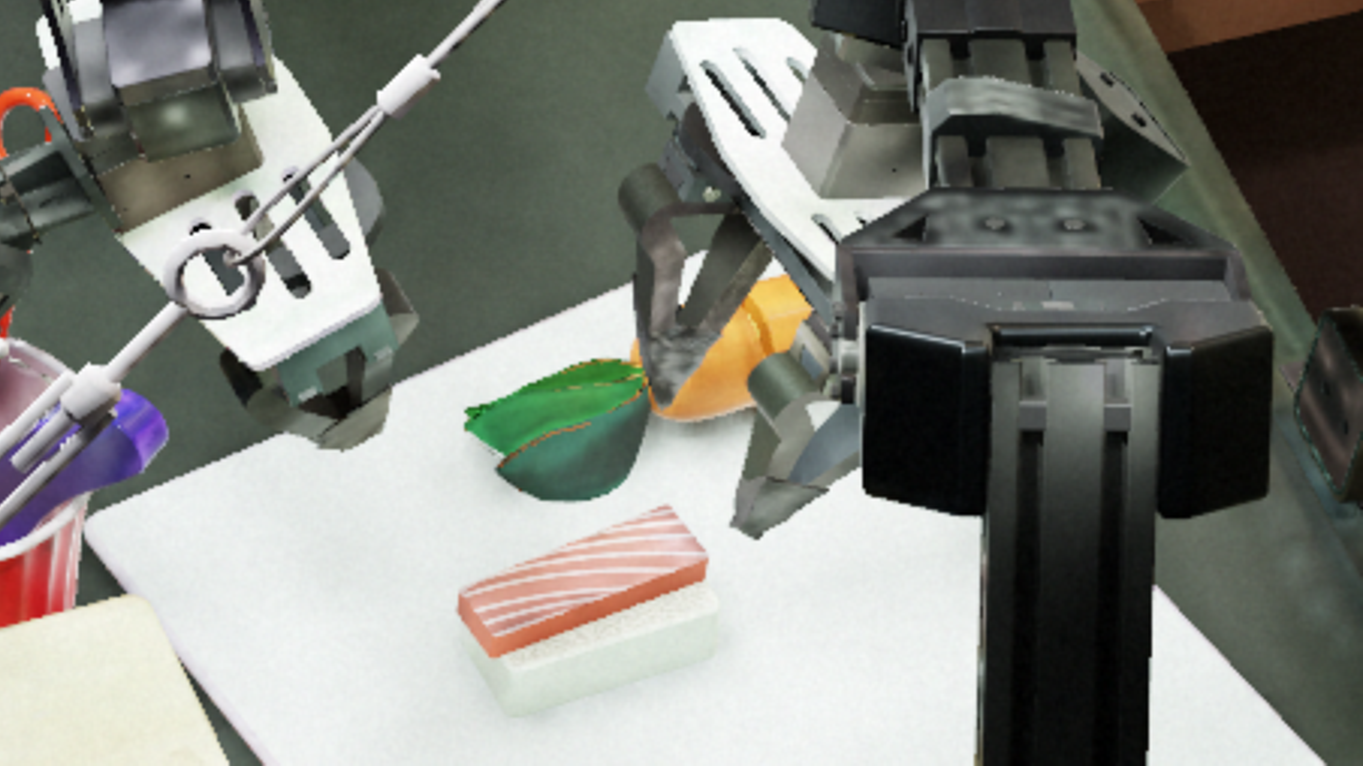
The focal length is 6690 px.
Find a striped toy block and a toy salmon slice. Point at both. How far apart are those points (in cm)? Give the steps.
Striped toy block: pixel (568, 667), depth ≈ 204.6 cm
Toy salmon slice: pixel (604, 583), depth ≈ 205.0 cm
Offset in the image plane ≈ 2.8 cm
Depth offset = 205.0 - 204.6 = 0.4 cm
Distance = √(offset in the image plane² + depth offset²) = √(2.8² + 0.4²) = 2.8 cm
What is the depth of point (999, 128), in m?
1.734
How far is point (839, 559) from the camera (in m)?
2.105
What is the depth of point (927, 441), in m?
1.587
